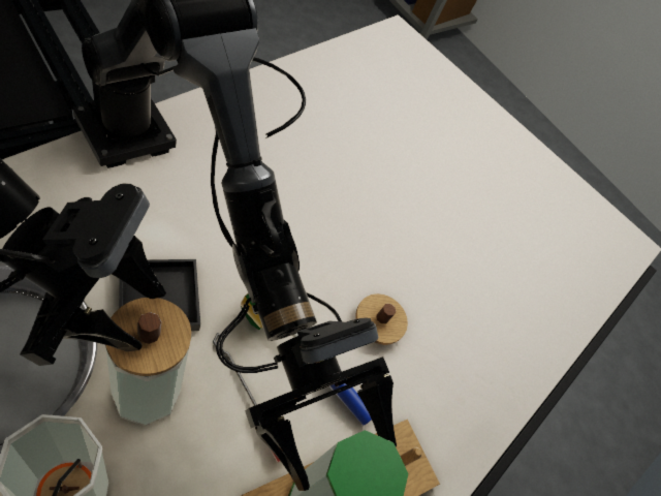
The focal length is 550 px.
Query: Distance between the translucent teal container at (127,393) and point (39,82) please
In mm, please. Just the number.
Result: 618
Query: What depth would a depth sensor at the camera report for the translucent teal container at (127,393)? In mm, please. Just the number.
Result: 587
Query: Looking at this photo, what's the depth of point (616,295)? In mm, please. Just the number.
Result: 1032
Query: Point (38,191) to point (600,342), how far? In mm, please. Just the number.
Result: 952
